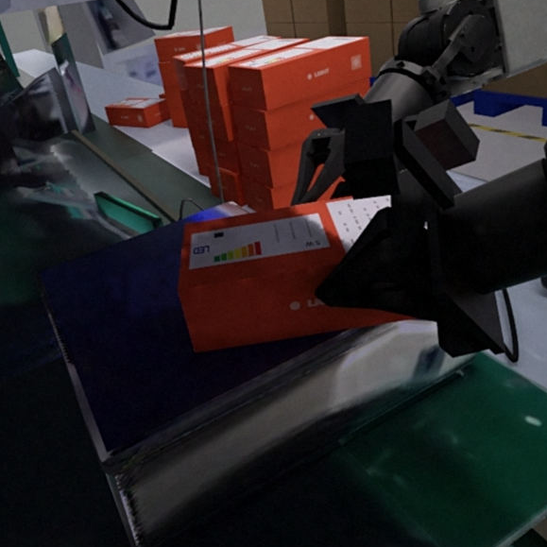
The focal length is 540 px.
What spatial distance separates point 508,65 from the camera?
0.499 meters

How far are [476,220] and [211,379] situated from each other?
0.192 meters

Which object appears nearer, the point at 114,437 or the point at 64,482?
the point at 114,437

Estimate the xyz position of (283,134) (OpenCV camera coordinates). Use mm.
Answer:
(14, -196, 749)

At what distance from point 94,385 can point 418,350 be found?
24.2 centimetres

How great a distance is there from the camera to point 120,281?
19.40 inches

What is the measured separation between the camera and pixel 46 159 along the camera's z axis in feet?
4.757

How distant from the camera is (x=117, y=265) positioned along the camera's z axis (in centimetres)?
51.9

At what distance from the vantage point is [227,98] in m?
0.795

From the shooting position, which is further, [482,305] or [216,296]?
[216,296]

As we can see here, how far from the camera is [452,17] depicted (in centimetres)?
44.9

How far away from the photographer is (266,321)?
374 mm

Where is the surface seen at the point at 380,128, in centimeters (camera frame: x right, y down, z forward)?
(5.0, -6.8, 25.0)

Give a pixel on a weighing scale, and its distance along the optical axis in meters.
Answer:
(154, 384), 0.363 meters

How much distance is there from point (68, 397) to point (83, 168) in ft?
3.012

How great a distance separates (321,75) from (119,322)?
0.485 meters

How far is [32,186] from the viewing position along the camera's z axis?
1.255 meters

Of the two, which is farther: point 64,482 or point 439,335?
point 64,482
